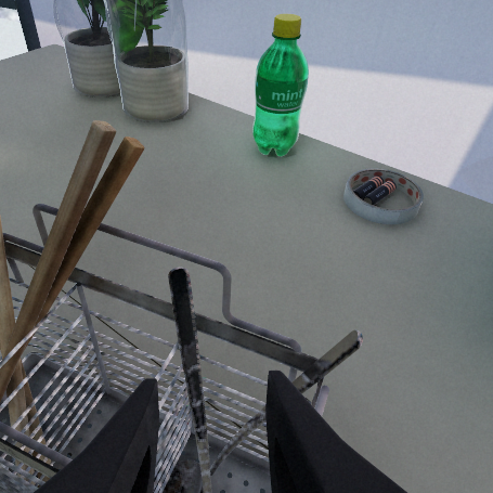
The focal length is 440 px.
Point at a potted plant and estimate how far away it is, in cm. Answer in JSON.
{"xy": [139, 30], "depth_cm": 56.3}
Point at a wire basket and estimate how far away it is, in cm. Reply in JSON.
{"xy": [70, 405], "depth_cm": 30.1}
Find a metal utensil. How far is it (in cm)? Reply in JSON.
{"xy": [350, 347], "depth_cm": 16.9}
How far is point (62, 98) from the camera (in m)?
0.710
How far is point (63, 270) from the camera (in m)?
0.200
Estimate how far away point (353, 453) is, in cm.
6.8
